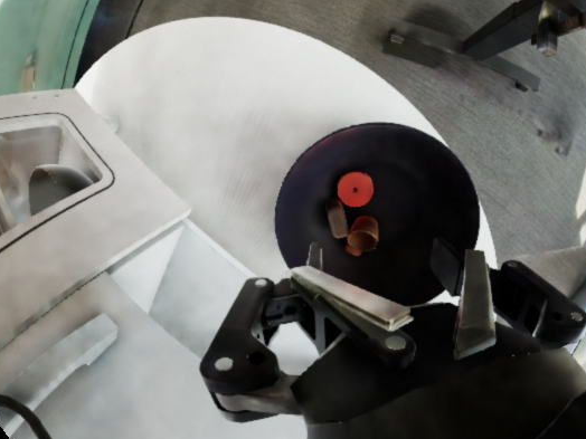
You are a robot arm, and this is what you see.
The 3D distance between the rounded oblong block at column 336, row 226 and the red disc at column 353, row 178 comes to 4.8 cm.
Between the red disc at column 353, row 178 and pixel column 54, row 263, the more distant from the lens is the red disc at column 353, row 178.
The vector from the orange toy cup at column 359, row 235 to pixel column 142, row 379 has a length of 22.7 cm.
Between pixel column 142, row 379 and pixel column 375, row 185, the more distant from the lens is pixel column 375, row 185.
